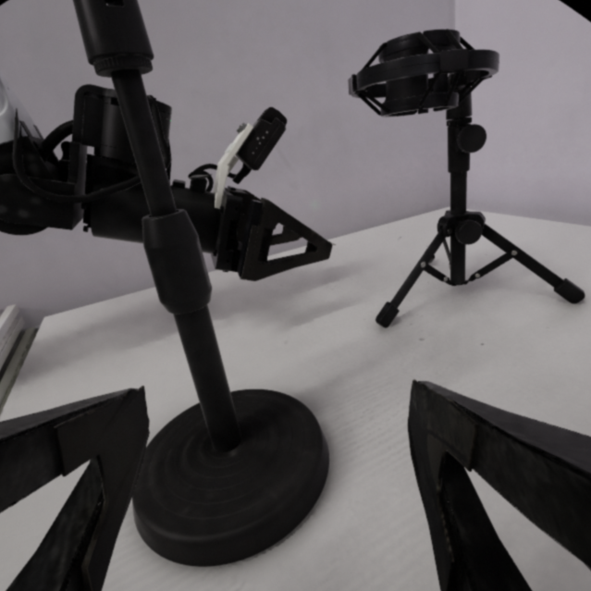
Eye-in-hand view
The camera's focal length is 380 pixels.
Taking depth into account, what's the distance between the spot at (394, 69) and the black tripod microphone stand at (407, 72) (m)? 0.008m.
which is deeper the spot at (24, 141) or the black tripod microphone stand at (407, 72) The spot at (24, 141).
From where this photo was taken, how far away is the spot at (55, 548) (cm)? 7.2cm.
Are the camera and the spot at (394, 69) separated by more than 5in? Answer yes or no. Yes.
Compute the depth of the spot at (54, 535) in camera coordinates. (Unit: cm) 7.4cm.
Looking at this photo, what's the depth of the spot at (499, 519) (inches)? 6.9in.
